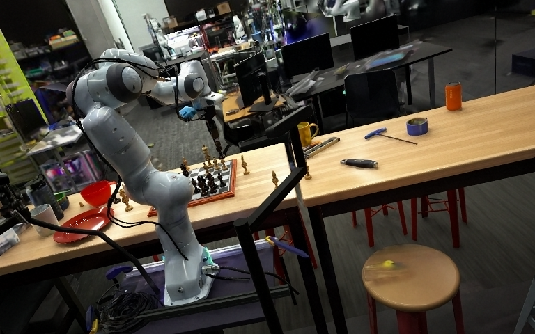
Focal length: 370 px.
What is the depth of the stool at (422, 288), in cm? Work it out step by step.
Physical span ≈ 30.8 cm
Edge pixels: (365, 288), (459, 288)
Span in the image = 459 - 365 = 94 px
Depth = focal length × physical span / span in the image = 370 × 30.8 / 94 = 121.2 cm
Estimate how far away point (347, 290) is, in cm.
225.6
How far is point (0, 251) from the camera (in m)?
1.576
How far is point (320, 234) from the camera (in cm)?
147.3
